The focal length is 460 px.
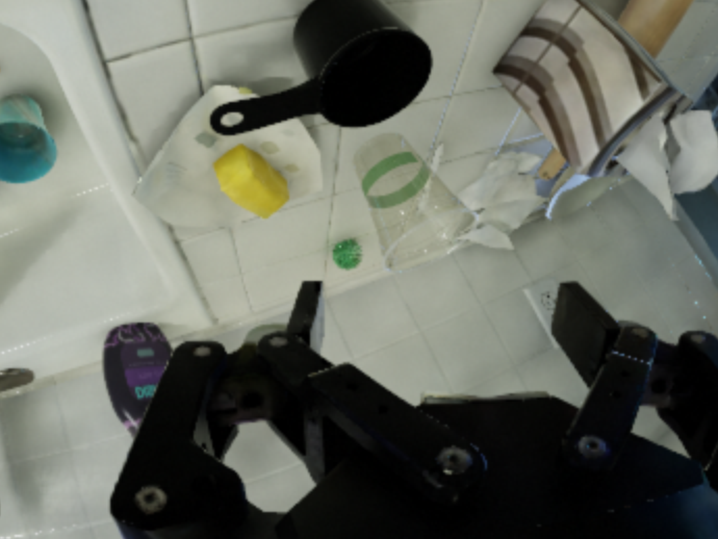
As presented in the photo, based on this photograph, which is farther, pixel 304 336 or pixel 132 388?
pixel 132 388

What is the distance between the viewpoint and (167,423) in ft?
0.273

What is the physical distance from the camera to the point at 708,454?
0.294 feet

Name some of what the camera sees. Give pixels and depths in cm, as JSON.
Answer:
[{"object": "clear cup", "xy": [417, 194], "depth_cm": 37.0}, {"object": "black measuring cup", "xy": [381, 75], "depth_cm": 30.0}, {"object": "yellow butter", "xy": [252, 190], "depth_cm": 35.1}, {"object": "striped tissue box", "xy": [619, 80], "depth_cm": 29.0}, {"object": "crumpled white napkin", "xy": [488, 192], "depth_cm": 60.9}]

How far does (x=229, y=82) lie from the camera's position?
28.6 cm

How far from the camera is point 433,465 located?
0.071m

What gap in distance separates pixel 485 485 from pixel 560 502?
1.4 cm

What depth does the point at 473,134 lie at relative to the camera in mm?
477

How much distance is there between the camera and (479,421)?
90mm

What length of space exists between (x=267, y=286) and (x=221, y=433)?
49.3 cm

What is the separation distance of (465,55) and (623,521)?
0.390 metres

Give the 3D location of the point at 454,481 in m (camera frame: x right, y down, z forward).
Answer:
(0.015, 0.034, 0.068)

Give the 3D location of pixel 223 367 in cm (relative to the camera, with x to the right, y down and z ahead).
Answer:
(-3.3, 2.4, 10.8)

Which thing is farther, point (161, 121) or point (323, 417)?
point (161, 121)

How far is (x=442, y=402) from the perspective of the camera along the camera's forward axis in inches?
3.84

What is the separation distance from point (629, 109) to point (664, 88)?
1.33 inches

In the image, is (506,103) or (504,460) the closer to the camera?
(504,460)

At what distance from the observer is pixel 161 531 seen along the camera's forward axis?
0.061 m
